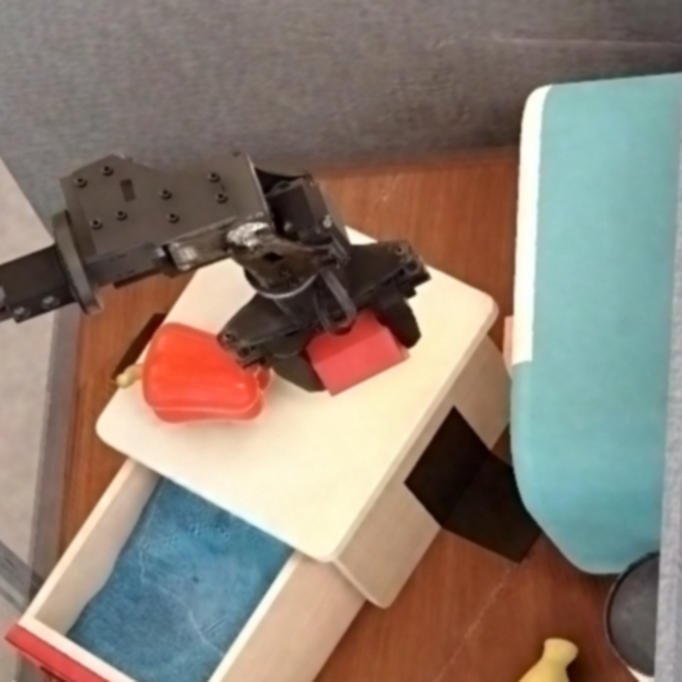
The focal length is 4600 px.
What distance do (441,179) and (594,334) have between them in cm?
25.6

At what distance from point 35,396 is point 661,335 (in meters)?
1.117

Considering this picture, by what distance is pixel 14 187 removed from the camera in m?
3.266

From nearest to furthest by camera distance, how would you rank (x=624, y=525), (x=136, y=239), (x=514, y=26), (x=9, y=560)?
(x=136, y=239)
(x=624, y=525)
(x=514, y=26)
(x=9, y=560)

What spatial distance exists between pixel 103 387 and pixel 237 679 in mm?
231

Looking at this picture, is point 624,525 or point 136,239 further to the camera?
point 624,525

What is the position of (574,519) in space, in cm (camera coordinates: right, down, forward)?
(11.0, 8.4, 216.2)

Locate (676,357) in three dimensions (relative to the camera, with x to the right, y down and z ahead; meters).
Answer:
(0.145, 0.007, 1.980)

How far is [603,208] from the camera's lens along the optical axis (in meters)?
2.173

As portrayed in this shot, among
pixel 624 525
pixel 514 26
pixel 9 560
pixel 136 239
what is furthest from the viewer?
pixel 9 560

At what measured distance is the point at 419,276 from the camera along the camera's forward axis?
215.1 cm

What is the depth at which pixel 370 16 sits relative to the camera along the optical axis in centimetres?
235.8

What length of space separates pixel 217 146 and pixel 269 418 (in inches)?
10.15

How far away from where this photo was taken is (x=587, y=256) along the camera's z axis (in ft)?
7.105

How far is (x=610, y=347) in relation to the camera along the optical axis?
214.4 centimetres

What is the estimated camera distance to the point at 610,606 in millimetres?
2173

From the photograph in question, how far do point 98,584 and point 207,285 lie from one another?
0.160 m

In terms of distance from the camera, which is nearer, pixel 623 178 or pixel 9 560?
pixel 623 178

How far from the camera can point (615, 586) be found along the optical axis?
217.3cm

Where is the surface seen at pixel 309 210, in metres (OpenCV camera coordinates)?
(-0.014, -0.059, 2.069)

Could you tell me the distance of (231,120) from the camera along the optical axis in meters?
2.436

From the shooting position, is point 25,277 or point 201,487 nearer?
point 25,277

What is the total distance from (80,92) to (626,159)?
0.372 meters
